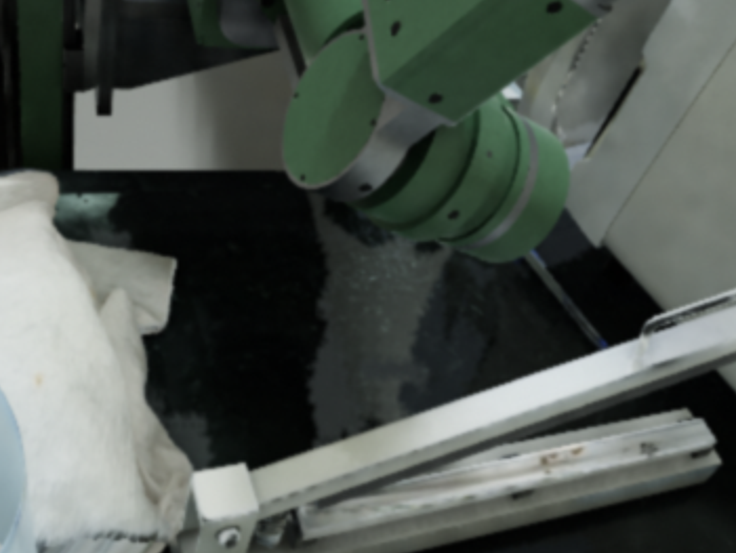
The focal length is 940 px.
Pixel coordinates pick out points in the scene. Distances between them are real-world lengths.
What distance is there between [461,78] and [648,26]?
0.452 metres

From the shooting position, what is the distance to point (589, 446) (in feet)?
2.091

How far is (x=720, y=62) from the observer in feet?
2.072

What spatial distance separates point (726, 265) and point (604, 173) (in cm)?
12.4

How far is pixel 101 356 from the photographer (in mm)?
520

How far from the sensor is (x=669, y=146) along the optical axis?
0.683 m

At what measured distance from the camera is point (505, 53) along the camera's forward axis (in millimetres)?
393

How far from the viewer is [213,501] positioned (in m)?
0.494

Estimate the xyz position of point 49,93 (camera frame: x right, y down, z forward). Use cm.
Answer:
(-26.5, -15.2, 77.2)

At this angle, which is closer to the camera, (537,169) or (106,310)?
(537,169)

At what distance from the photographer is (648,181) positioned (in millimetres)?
708

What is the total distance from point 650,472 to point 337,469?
26.0 centimetres

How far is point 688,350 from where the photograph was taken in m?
0.557

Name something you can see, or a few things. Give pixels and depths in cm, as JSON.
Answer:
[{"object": "pen", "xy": [583, 320], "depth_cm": 77.6}]

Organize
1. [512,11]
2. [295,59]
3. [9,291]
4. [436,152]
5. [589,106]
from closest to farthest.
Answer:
1. [512,11]
2. [436,152]
3. [9,291]
4. [295,59]
5. [589,106]

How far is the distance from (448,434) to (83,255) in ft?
1.064

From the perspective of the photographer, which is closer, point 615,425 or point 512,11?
point 512,11

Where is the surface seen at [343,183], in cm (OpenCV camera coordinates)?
(-1.2, -4.4, 44.7)
